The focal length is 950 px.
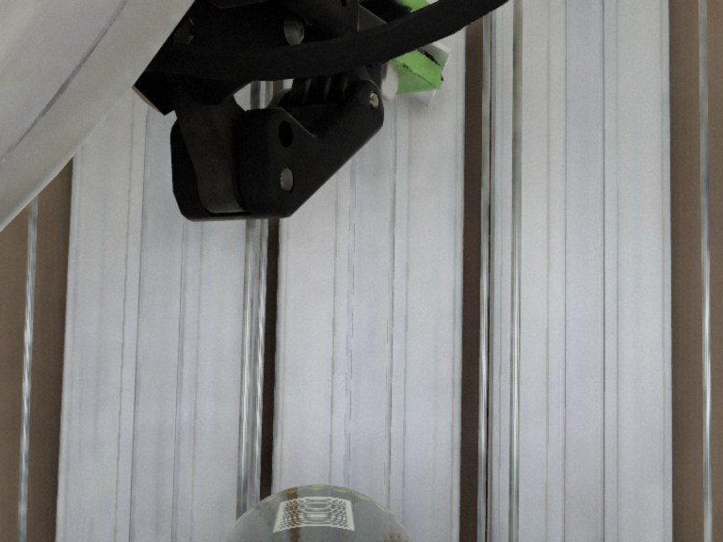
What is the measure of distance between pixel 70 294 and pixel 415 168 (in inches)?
5.03

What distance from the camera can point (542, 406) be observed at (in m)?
0.331

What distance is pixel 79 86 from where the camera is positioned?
0.309ft

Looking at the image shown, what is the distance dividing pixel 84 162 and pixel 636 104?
19.8 cm

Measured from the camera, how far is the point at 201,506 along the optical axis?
1.063 ft

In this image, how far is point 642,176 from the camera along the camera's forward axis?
0.339 m

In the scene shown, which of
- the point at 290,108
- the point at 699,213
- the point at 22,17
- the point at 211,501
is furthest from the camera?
the point at 699,213

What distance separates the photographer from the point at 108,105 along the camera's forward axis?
0.329ft

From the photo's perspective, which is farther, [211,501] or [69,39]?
[211,501]

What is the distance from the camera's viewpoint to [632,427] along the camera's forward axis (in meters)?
0.331

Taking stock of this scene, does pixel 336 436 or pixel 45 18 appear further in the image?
pixel 336 436

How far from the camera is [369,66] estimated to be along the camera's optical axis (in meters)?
0.253

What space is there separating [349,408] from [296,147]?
14.1 centimetres

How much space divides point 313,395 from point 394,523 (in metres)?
0.117

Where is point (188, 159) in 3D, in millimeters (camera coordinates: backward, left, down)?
(-211, 38, -25)

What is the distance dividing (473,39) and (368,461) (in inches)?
6.27

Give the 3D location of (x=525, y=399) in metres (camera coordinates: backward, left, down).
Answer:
(-0.331, -0.058, 0.045)

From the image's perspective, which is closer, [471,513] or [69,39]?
[69,39]

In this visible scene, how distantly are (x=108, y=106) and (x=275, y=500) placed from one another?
136 millimetres

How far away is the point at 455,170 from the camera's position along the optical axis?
1.105 ft

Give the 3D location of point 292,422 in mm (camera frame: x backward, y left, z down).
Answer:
(-327, 24, 53)

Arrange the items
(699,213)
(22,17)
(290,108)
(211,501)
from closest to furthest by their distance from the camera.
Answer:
(22,17) < (290,108) < (211,501) < (699,213)

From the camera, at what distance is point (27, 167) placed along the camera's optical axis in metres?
0.100
